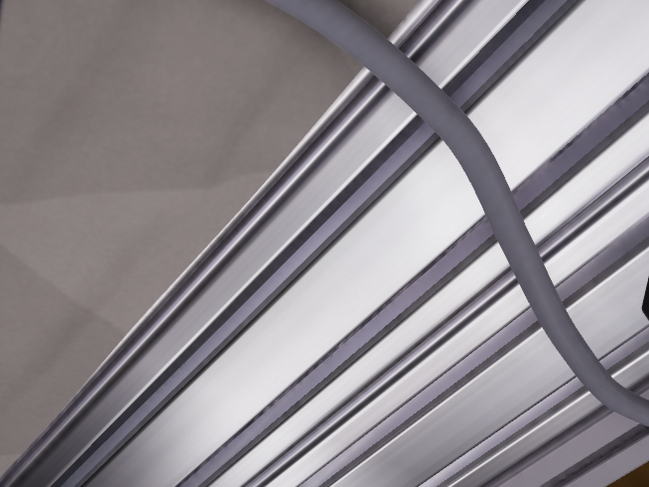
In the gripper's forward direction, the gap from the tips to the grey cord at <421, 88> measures 12.1 cm.
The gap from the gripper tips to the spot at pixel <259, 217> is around 16.8 cm.
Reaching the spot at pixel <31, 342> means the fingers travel 6.6 cm left, 12.5 cm down and 15.3 cm forward.
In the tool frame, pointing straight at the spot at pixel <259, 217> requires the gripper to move down.
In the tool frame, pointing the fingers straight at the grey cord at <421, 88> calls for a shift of 4.2 cm right and 3.0 cm down.
